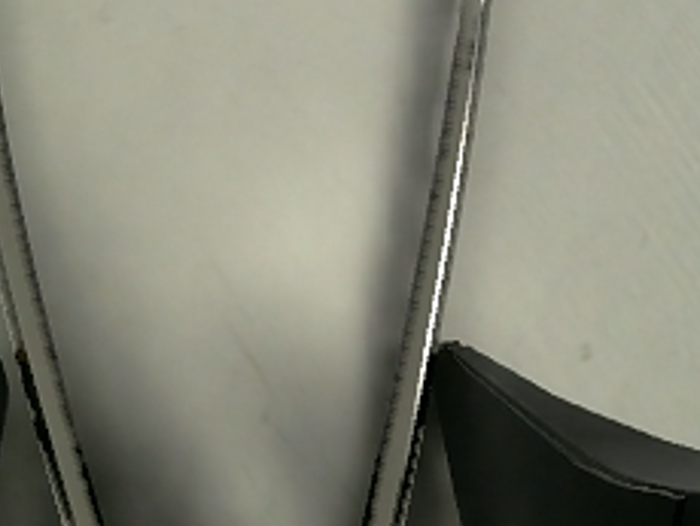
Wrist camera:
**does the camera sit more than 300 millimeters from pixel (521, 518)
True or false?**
false

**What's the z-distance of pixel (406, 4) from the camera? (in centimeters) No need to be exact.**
18 centimeters

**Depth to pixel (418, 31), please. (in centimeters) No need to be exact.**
18 centimeters

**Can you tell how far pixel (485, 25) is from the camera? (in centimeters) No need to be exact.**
15 centimeters

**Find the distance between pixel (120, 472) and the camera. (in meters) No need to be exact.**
0.15 meters

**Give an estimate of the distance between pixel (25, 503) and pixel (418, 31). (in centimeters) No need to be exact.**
13 centimeters

